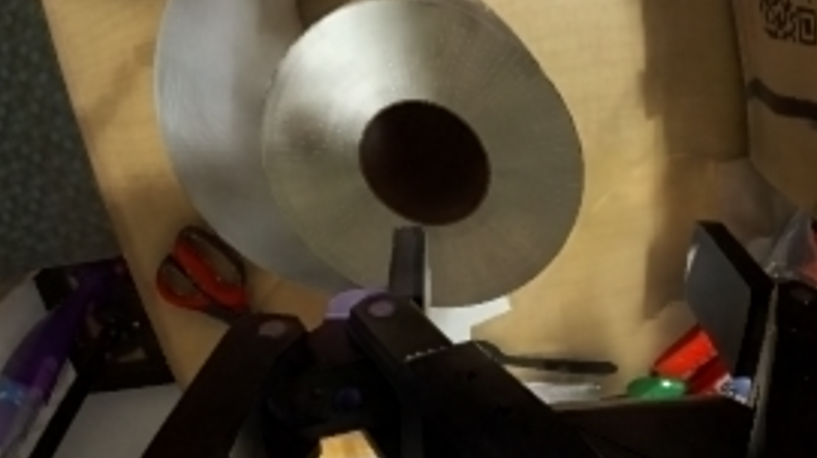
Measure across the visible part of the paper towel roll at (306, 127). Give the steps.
Actual span ≈ 15.3 cm
Edges: (156, 108), (584, 162)
Span in pixels = sqrt((584 - 156)^2 + (162 - 108)^2) = 431 px
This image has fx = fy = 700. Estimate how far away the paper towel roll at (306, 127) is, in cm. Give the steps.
Depth = focal length * actual span / span in pixels = 700 * 15.3 / 431 = 24.8 cm
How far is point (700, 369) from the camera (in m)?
0.574
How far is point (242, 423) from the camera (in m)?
0.092
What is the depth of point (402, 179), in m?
0.271
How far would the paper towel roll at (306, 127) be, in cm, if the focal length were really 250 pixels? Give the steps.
Depth = focal length * actual span / span in pixels = 250 * 15.3 / 431 = 8.9 cm
